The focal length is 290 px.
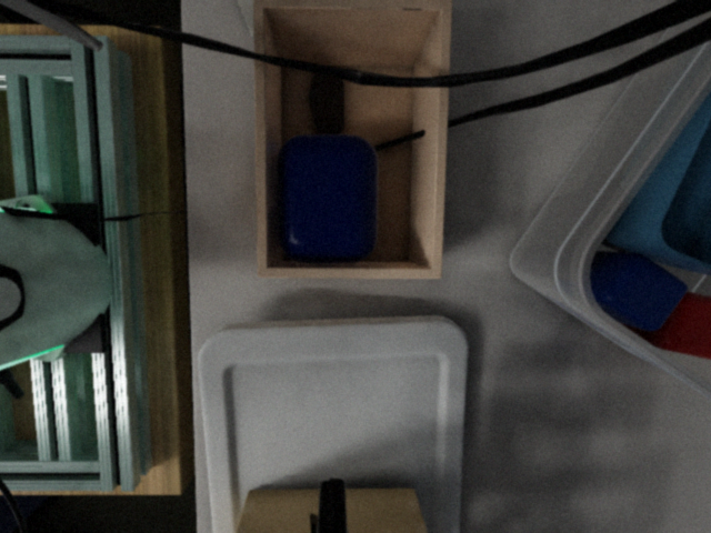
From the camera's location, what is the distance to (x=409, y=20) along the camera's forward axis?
0.183 metres

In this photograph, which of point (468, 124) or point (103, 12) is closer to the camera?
point (468, 124)

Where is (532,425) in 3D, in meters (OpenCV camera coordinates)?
(0.157, 0.143, 0.274)

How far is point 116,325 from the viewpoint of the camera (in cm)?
32.0

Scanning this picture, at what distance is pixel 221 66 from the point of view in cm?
22.5

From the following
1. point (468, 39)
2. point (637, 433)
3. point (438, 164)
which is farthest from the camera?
point (637, 433)

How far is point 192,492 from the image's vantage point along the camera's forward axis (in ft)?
3.823

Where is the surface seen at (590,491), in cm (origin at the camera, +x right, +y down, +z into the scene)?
(21.3, 20.6, 28.5)

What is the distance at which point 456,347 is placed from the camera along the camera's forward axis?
244 mm

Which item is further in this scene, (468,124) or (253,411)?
(468,124)

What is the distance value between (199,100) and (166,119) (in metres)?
0.167

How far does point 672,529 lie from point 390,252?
1.220 ft

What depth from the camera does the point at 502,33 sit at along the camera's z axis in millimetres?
242

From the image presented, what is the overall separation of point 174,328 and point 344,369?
264mm

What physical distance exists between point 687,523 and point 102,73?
0.731m

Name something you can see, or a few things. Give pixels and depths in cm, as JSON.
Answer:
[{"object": "blue rounded block", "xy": [334, 205], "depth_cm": 18.6}]

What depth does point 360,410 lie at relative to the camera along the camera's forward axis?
24.1cm

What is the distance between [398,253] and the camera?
24.3 centimetres
